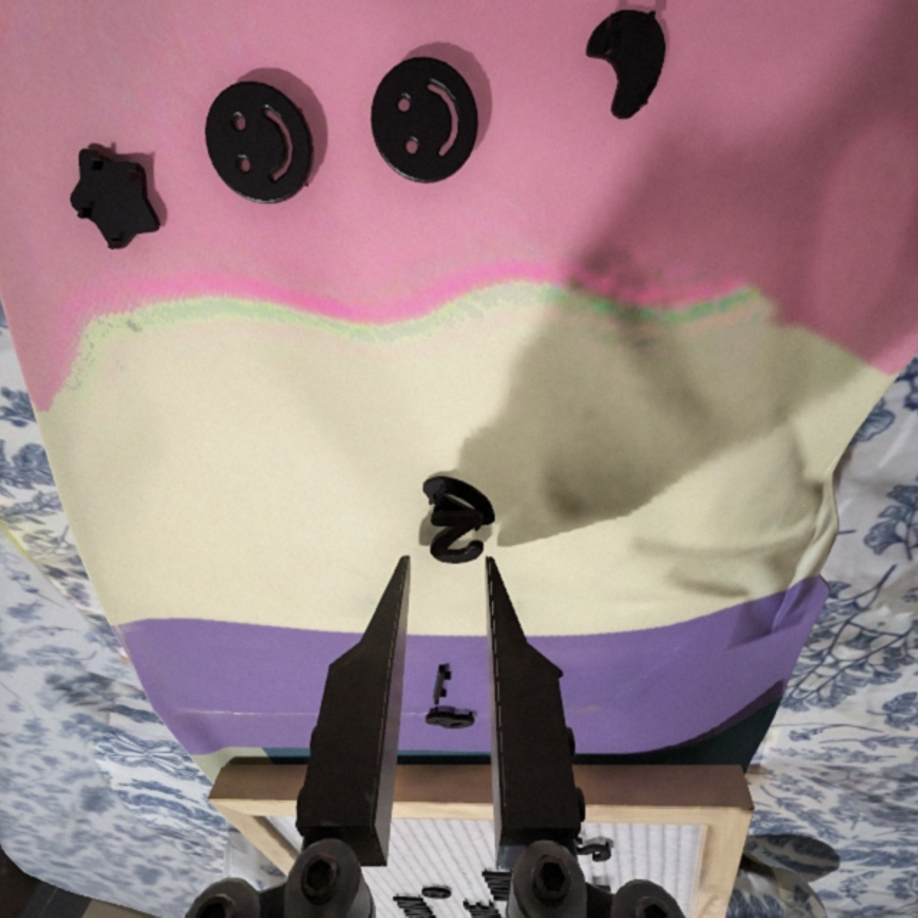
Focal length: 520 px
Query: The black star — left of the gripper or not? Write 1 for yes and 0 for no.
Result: 1
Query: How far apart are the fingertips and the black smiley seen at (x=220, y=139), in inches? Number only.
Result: 3.9
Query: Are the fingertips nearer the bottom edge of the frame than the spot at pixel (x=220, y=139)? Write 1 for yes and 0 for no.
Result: 1
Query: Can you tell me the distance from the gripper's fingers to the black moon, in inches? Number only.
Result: 4.4
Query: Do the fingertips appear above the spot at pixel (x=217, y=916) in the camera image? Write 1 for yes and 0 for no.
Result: 1
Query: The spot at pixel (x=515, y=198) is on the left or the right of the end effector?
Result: right
